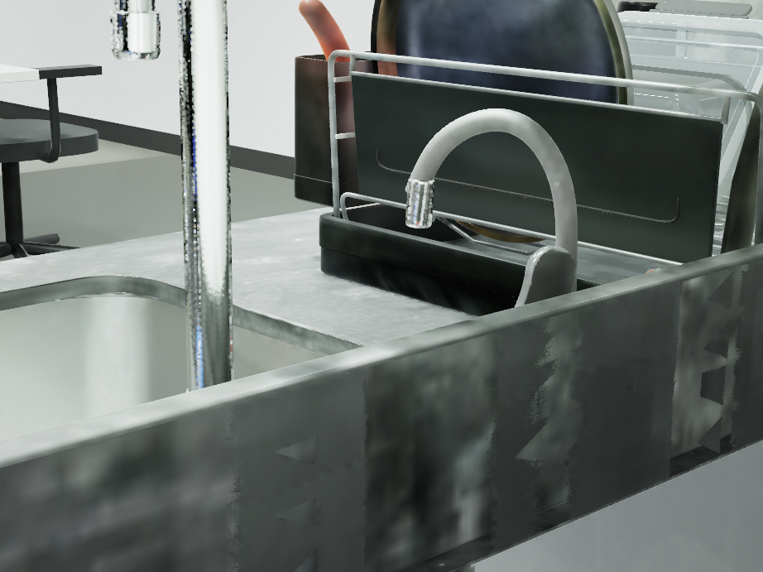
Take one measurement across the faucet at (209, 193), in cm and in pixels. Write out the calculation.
Physical size ~ 1.9 cm
Edge pixels: (182, 194), (230, 193)
Size in the image = sqrt((230 - 182)**2 + (194 - 193)**2) = 48 px
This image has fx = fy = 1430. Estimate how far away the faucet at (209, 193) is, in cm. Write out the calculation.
Depth = focal length * physical size / size in the image = 1430 * 1.9 / 48 = 56.6 cm
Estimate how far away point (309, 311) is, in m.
0.978
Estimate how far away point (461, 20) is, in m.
0.988
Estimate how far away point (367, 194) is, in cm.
103.8
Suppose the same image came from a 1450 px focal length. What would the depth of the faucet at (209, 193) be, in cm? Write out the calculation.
Depth = focal length * physical size / size in the image = 1450 * 1.9 / 48 = 57.4 cm
